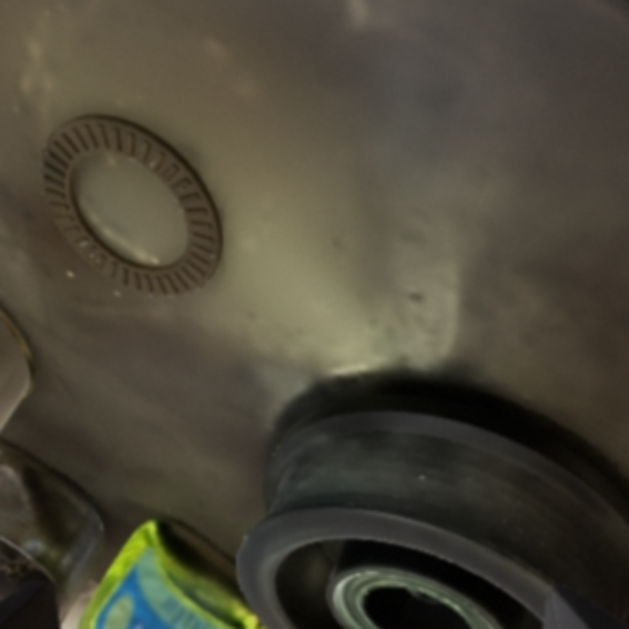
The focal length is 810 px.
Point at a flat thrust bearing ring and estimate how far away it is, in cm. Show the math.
Position in the image: (121, 134)
Edges: (55, 129), (207, 281)
Size in pixels = sqrt((207 - 55)**2 + (281 - 129)**2) = 215 px
Physical size ~ 6.5 cm
Distance from the camera = focal length * physical size / size in pixels = 810 * 6.5 / 215 = 24.5 cm
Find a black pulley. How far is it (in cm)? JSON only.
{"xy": [485, 513], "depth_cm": 23.6}
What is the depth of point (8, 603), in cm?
10.4
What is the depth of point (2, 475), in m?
0.397
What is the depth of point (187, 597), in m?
0.376
